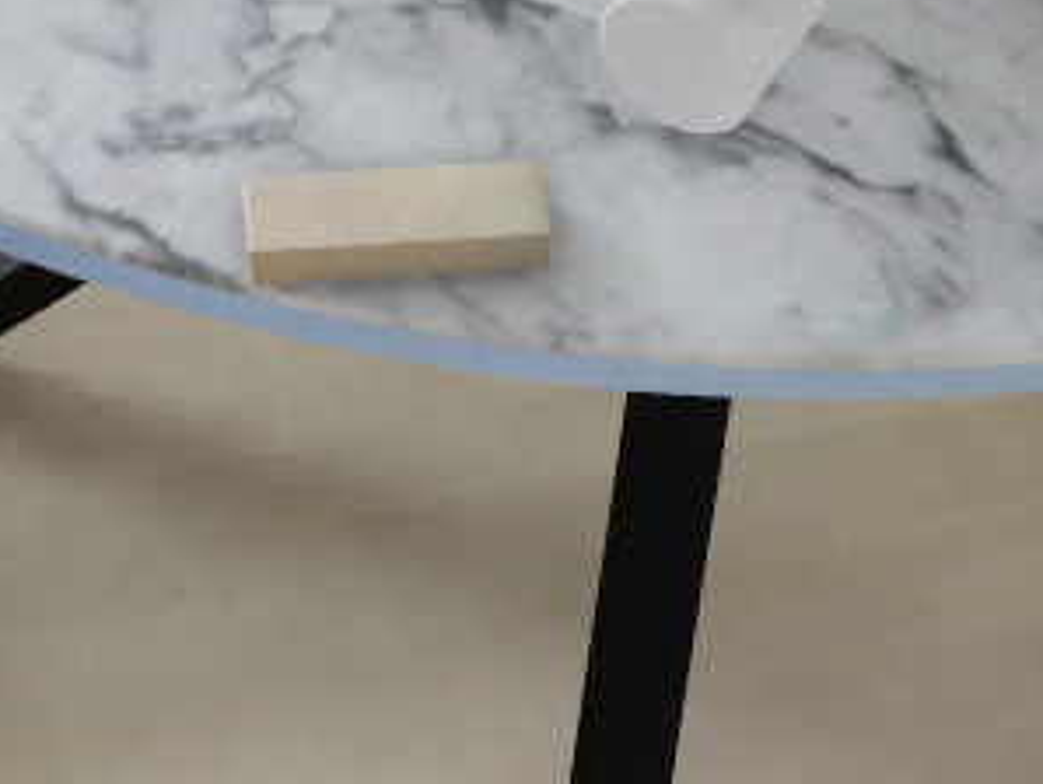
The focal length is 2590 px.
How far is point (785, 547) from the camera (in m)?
1.509
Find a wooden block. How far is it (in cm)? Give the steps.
Location: (348, 208)
Edges: (245, 232), (549, 213)
Size in pixels = √((549 − 245)² + (232 − 213)²) = 305 px
True size ≈ 7.7 cm
Depth = focal length × true size / size in pixels = 2590 × 7.7 / 305 = 65.4 cm
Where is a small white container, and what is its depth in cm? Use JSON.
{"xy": [694, 68], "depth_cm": 68.4}
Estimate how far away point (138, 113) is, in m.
0.688
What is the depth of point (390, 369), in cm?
155.3
